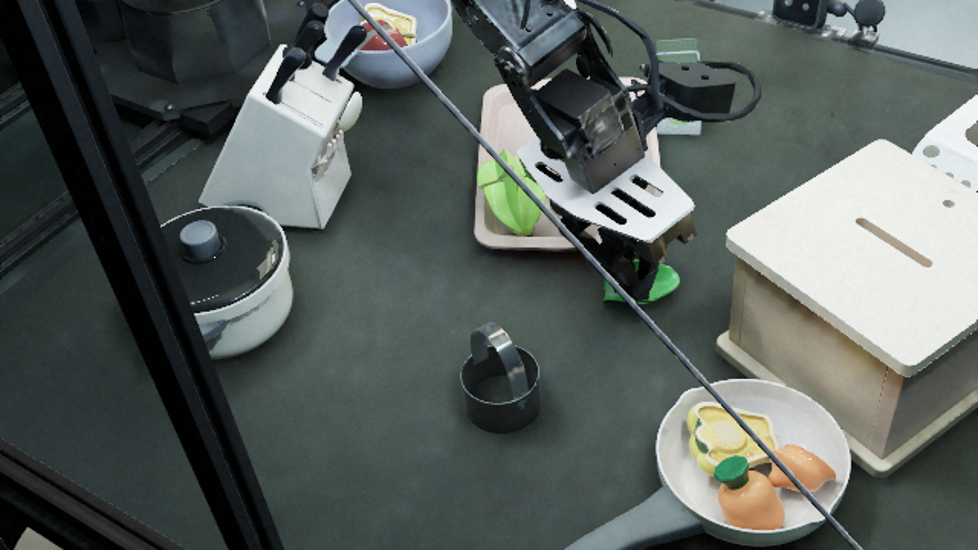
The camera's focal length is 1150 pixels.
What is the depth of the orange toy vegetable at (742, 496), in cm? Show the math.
True size ≈ 3.4 cm
Opposite edges: (719, 504), (773, 487)
Size in pixels = √((773 − 719)² + (504 − 487)²) = 57 px
Distance from the camera = focal length × true size / size in pixels = 1150 × 3.4 / 57 = 68.6 cm
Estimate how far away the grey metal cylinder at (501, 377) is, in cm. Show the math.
True size ≈ 5.3 cm
Opposite edges: (461, 381), (539, 374)
Size in pixels = √((539 − 461)² + (381 − 374)²) = 78 px
Distance from the camera = focal length × true size / size in pixels = 1150 × 5.3 / 78 = 78.1 cm
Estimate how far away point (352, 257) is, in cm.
91.8
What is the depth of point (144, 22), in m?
1.02
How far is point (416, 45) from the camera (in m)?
1.03
